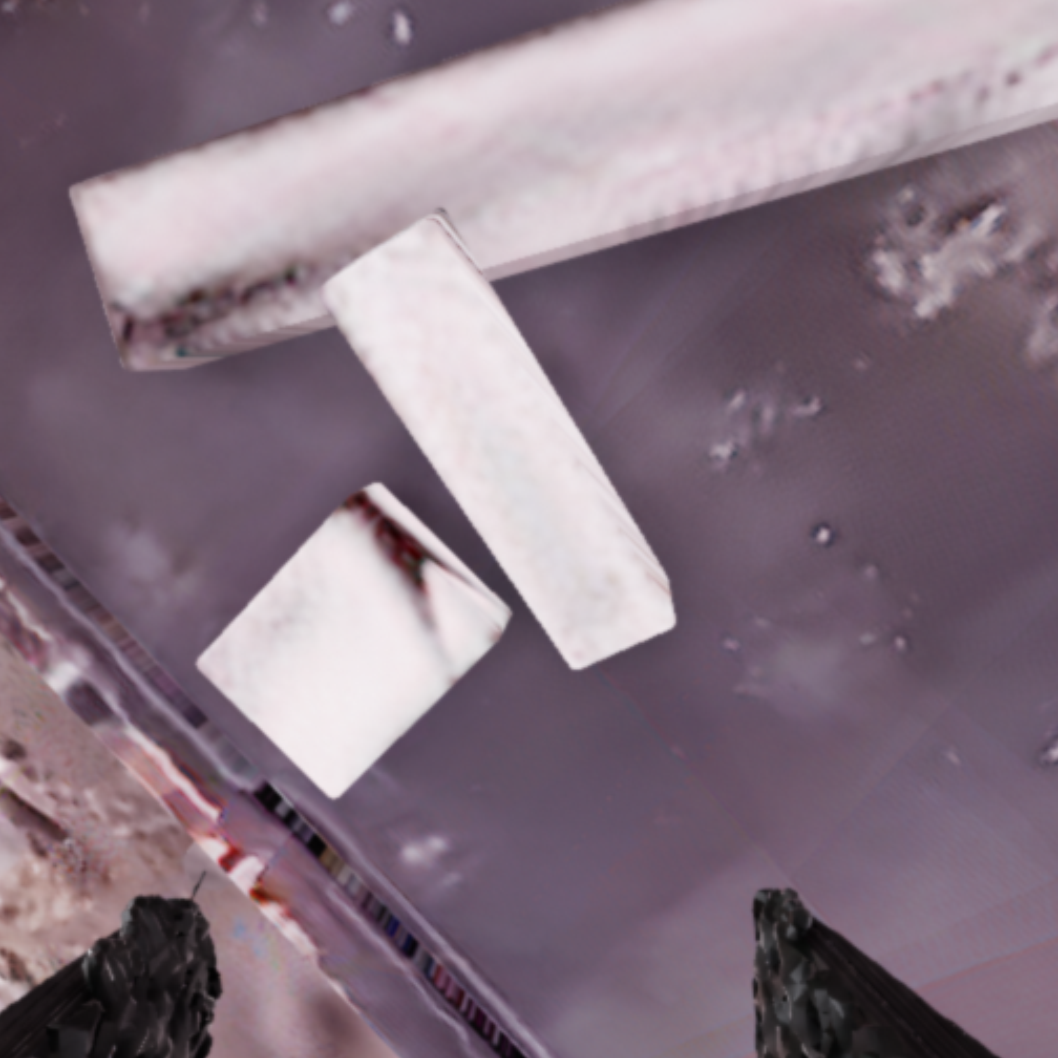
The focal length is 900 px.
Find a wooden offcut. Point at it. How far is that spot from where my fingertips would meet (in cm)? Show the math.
Where the fingertips would meet: at (479, 952), depth: about 8.8 cm
Wooden offcut: at (572, 574), depth: about 21.9 cm
Ahead = object depth - fingertip depth = 21.9 - 8.8 = 13.1 cm
Right of the fingertips: about 1.8 cm
Down from the fingertips: about -2.5 cm
Total distance = sqrt(ahead^2 + right^2 + down^2) = sqrt(13.1^2 + 1.8^2 + (-2.5)^2) = 13.5 cm
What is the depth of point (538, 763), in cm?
26.3
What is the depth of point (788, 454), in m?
0.24
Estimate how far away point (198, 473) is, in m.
0.27
